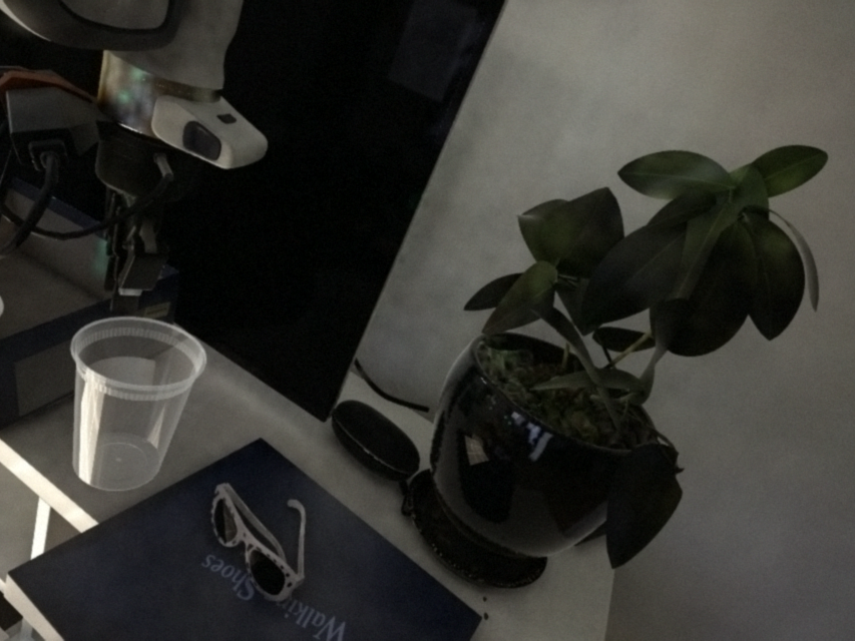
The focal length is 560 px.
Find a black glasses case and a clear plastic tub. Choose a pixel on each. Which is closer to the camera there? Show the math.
Black glasses case: pixel (391, 438), depth: about 70.0 cm
Clear plastic tub: pixel (141, 383), depth: about 59.9 cm
Depths: 59.9 < 70.0
Closer: clear plastic tub
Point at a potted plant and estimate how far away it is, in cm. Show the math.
Location: (506, 441)
Edge pixels: (470, 539), (730, 171)
Size in the image = sqrt((730 - 470)^2 + (539 - 171)^2) = 451 px
True size: about 41.8 cm
Distance = focal length * true size / size in the image = 560 * 41.8 / 451 = 51.9 cm
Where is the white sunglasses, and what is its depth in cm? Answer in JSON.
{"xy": [277, 582], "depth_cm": 47.3}
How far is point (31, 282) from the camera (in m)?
0.77
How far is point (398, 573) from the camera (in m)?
0.56
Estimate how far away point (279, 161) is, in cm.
66.1
